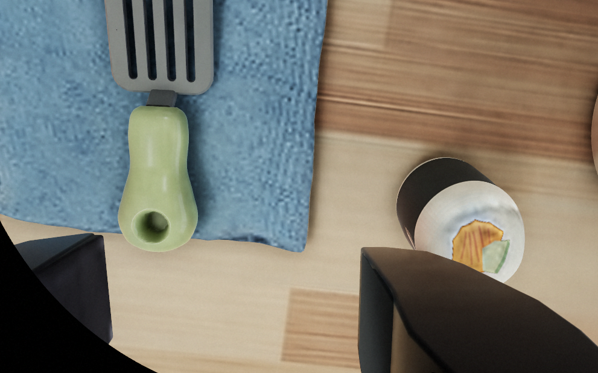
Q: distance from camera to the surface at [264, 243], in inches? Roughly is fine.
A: 6
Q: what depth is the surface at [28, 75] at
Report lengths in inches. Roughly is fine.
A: 6
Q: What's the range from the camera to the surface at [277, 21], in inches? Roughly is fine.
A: 6
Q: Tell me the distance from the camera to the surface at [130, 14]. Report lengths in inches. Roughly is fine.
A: 6
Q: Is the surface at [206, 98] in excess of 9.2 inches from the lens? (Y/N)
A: N
